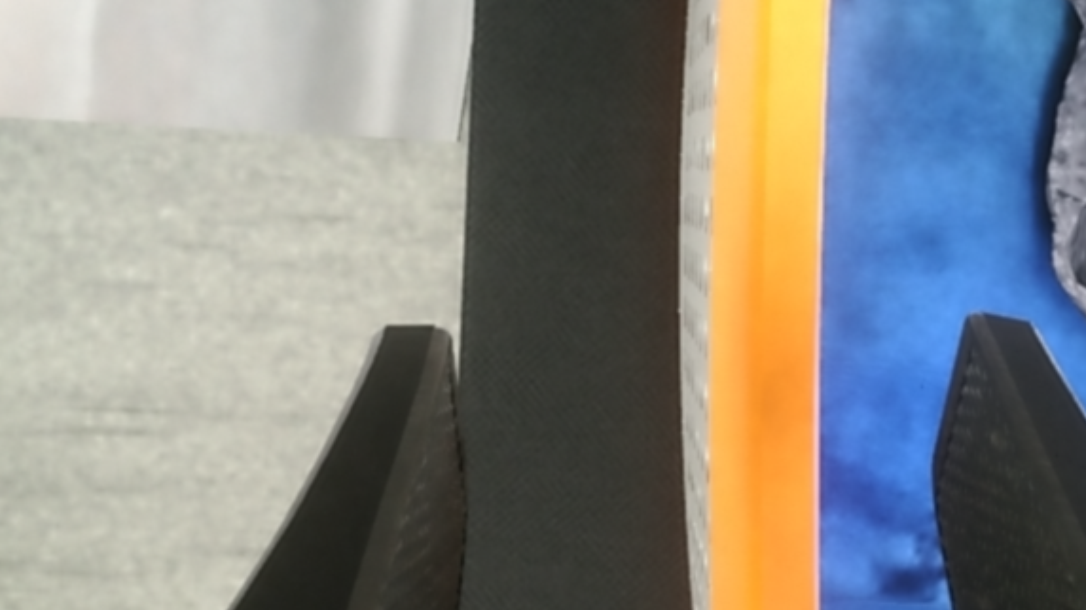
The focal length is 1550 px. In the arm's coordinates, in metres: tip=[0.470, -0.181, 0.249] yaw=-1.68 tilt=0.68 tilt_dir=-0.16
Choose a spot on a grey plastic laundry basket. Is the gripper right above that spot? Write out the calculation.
Grey plastic laundry basket: at (736, 497)
Where the gripper would land: (618, 235)
Error right in the picture ≈ 0.006 m
Error up in the picture ≈ -0.013 m
Picture right, in the arm's axes = (cos(yaw), sin(yaw)) = (cos(-1.68), sin(-1.68)) = (-0.109, -0.994)
Picture up, in the arm's axes = (-sin(yaw), cos(yaw)) = (0.994, -0.109)
Move = error right × picture right + error up × picture up = 0.006 × (-0.109, -0.994) + (-0.013) × (0.994, -0.109) = (-0.014, -0.005) m
Target = tip + move = (0.470, -0.181) + (-0.014, -0.005) = (0.456, -0.186) m
Length of the move = √((-0.014)² + (-0.005)²) = 0.015 m
Lined up (within 0.02 m)? 0.015 < 0.02, so yes
